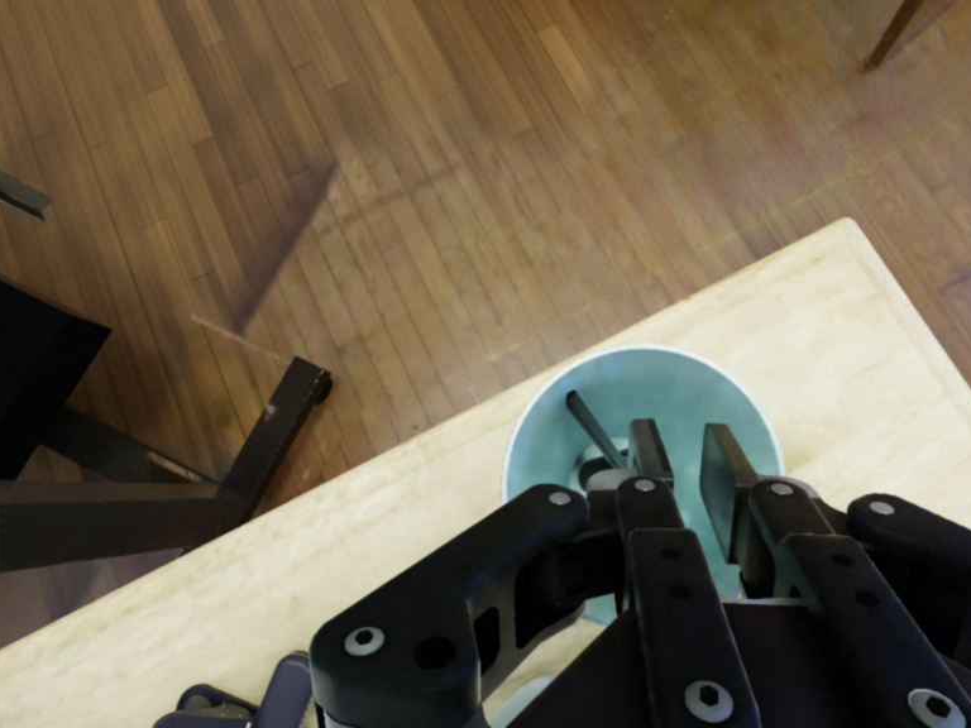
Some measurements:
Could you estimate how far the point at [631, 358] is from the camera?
0.202 metres.

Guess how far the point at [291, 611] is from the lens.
0.301 metres.

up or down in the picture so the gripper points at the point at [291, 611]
Down.

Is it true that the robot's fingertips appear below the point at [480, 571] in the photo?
No.

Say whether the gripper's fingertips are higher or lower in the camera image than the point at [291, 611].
Higher.

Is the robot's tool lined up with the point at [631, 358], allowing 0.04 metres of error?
Yes.

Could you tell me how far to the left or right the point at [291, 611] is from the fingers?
0.175 metres left.

